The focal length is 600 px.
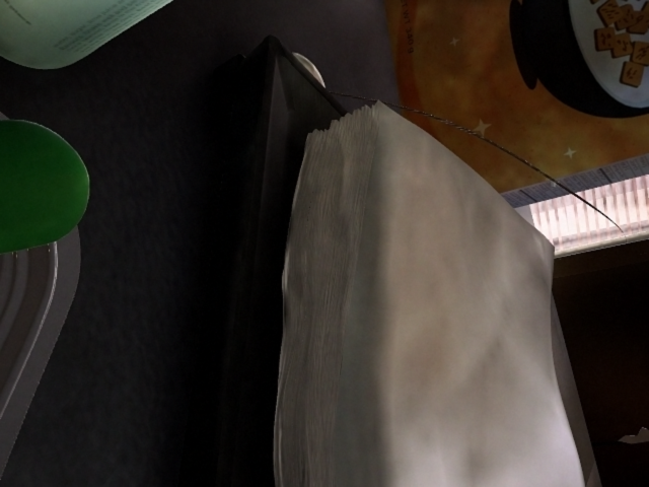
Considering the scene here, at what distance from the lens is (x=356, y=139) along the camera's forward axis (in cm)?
23.5

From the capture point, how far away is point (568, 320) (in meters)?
1.206

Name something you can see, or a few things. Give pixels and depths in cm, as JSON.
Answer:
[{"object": "black napkin holder", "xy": [285, 94], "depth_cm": 25.5}]

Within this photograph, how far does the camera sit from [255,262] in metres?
0.207

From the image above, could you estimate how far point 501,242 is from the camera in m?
0.290

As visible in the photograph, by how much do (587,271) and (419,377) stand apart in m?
1.094

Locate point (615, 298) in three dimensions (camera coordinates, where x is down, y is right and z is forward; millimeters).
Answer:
(107, 564, 1157)

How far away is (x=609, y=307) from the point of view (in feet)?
3.818

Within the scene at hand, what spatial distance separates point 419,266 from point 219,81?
123mm

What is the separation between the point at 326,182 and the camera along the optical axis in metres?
0.226

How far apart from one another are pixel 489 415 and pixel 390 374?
2.21 inches

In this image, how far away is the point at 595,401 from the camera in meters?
1.198

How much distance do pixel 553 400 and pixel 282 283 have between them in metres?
0.144

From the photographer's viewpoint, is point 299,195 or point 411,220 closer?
point 411,220

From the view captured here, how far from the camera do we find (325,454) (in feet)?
0.589

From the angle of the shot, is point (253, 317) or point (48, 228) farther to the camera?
point (253, 317)

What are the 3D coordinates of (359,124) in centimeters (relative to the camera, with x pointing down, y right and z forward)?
(-4.8, 1.4, 23.9)

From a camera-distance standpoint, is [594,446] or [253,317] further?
[594,446]
